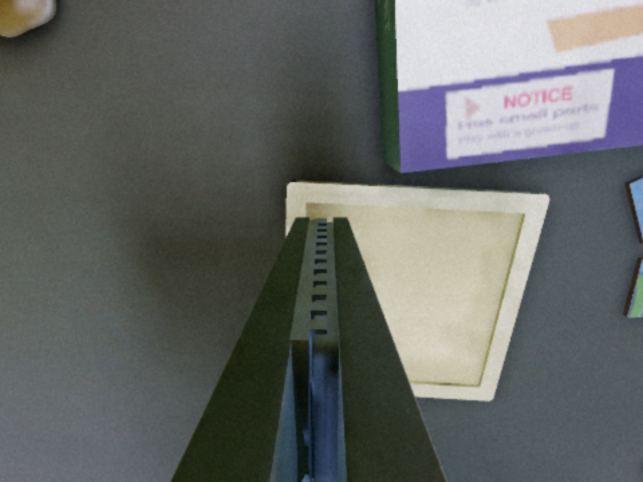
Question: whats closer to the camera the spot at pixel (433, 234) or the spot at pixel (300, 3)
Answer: spot at pixel (300, 3)

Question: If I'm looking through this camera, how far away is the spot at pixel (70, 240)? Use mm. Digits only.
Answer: 158

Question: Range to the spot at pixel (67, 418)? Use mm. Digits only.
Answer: 196

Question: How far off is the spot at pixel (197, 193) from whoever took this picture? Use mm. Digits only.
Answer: 150

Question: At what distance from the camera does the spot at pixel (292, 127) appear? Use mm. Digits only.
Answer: 140

